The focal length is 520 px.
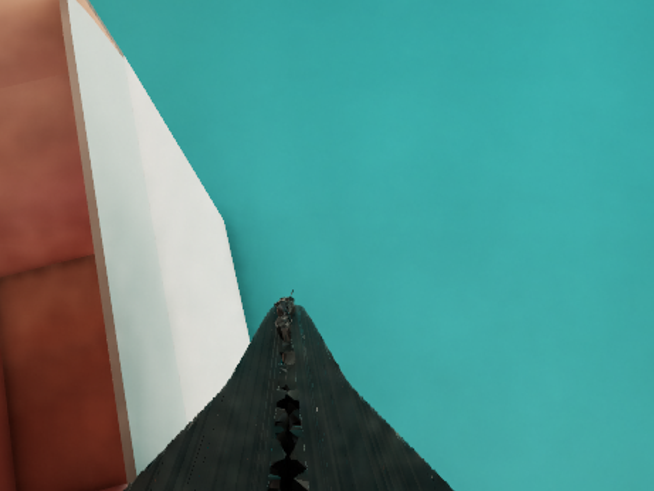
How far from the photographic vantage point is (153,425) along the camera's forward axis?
10.3cm

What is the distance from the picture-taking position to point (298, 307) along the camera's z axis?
102mm

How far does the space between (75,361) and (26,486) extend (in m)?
0.079

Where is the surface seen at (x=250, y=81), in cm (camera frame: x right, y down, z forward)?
(-5.8, -12.4, 38.4)

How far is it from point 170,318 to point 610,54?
1.341 feet

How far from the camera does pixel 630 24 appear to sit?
41.1 cm

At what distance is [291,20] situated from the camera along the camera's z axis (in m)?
0.394

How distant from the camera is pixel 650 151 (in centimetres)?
39.5

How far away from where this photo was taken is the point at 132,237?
0.375 feet

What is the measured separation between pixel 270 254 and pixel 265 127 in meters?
0.095

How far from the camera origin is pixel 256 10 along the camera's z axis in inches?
15.49

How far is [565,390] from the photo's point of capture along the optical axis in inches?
14.29

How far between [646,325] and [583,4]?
0.244m

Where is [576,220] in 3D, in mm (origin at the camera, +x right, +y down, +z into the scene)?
(175, -19, 382)

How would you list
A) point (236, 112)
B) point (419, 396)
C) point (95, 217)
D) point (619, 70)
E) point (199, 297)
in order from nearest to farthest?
1. point (95, 217)
2. point (199, 297)
3. point (419, 396)
4. point (236, 112)
5. point (619, 70)

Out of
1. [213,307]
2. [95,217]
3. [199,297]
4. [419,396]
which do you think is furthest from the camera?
[419,396]

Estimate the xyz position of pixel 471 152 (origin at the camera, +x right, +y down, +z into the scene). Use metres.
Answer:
(0.105, -0.069, 0.386)

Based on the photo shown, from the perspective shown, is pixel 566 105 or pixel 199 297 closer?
pixel 199 297

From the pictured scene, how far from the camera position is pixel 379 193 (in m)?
0.376

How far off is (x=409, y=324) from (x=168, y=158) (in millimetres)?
229

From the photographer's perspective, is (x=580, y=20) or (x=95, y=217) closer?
(x=95, y=217)

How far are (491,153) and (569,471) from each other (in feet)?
0.703

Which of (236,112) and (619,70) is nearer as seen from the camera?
(236,112)
